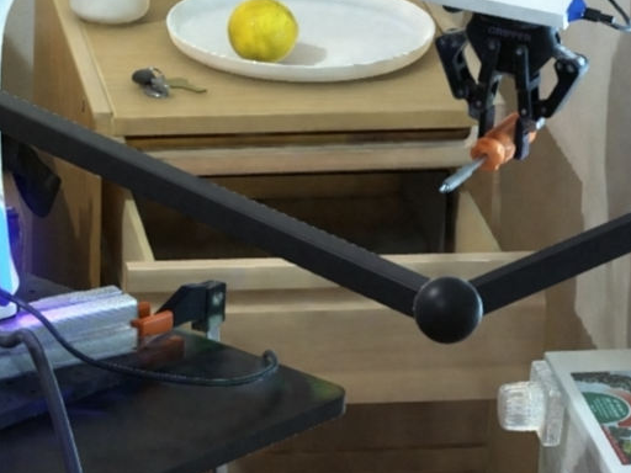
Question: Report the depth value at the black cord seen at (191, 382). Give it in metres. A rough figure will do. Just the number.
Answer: 3.2

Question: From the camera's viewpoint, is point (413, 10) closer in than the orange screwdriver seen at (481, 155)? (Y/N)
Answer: N

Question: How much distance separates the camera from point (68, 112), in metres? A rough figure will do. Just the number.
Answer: 4.1

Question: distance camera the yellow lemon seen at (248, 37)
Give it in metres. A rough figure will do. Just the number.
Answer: 4.0

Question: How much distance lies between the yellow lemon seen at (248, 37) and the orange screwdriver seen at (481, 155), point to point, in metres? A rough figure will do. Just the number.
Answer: 0.5

